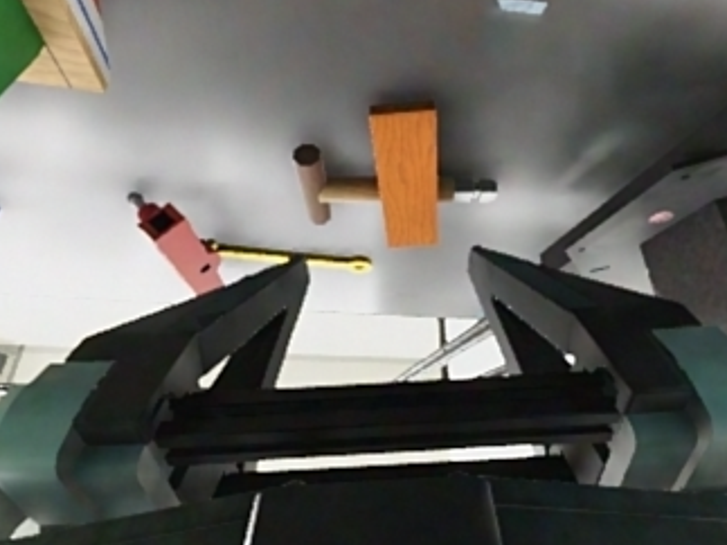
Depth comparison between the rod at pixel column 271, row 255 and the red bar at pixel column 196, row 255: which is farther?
I'd go with the rod.
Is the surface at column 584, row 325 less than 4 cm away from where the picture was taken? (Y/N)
N.
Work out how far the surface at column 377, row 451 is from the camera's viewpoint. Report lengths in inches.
Roughly 3.4 in.
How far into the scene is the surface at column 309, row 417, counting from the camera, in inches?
About 3.3 in from the camera.
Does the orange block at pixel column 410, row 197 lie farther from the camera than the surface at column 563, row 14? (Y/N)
Y.
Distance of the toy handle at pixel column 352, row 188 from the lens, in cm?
Maybe 24.3 cm.
